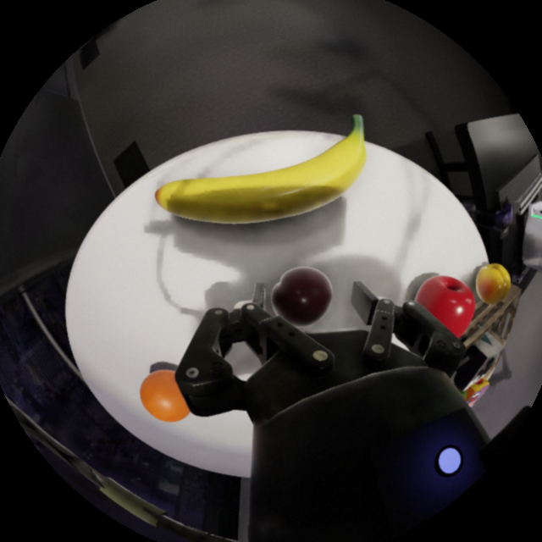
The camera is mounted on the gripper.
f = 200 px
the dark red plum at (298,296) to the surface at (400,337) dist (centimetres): 7.9
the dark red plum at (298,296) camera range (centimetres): 13.9
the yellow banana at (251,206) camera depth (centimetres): 12.9
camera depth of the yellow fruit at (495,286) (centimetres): 14.7
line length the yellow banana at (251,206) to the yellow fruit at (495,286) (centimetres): 31.6
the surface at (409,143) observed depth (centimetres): 100.1
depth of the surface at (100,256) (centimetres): 17.3
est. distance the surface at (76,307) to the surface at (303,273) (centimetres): 31.7
